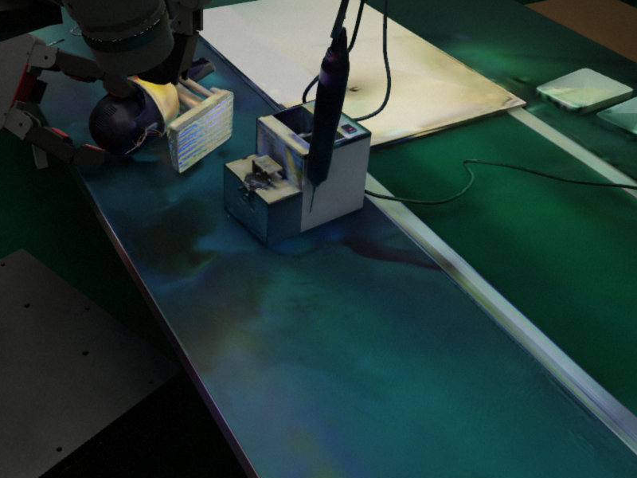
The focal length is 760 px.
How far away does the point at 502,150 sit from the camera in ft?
4.734

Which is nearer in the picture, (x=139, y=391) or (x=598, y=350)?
(x=598, y=350)

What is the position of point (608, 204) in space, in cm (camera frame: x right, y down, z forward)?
(49.9, -6.0, 132.4)

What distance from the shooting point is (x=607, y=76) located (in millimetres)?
1723

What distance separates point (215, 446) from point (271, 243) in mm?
784

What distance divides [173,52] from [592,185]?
76.7 centimetres

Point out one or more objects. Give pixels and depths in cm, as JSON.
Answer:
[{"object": "thin dark cable", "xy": [609, 185], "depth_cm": 133.1}, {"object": "round dark cover", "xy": [107, 135], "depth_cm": 126.1}, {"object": "white box", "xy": [588, 85], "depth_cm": 163.7}]

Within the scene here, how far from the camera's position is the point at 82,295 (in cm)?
154.2

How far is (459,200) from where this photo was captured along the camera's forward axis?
130.5 cm

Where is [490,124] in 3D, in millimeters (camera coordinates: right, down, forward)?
(342, -227, 1517)

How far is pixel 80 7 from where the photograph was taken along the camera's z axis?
0.689 meters

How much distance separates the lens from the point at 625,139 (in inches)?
59.13

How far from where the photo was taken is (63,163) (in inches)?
104.02

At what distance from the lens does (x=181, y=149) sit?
126.9 centimetres

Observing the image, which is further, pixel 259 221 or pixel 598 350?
pixel 259 221

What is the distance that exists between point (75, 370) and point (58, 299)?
7.89 inches

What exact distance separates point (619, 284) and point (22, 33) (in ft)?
3.000

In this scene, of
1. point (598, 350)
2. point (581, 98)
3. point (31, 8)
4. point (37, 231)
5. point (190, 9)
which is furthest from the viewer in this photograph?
point (37, 231)
